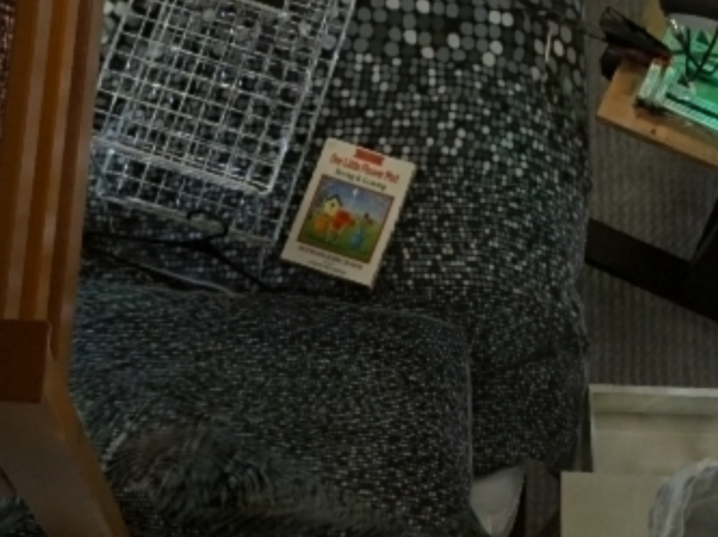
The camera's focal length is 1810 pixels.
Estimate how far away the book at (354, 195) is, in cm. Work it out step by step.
Actual size ≈ 19.5 cm
Opposite edges: (325, 275), (371, 151)
Size in the image = sqrt((371 - 325)^2 + (275 - 151)^2) = 132 px
Depth = focal length * actual size / size in the image = 1810 * 19.5 / 132 = 267.4 cm
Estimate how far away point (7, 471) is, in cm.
169.0
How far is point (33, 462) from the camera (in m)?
1.65
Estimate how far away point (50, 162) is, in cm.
161.9
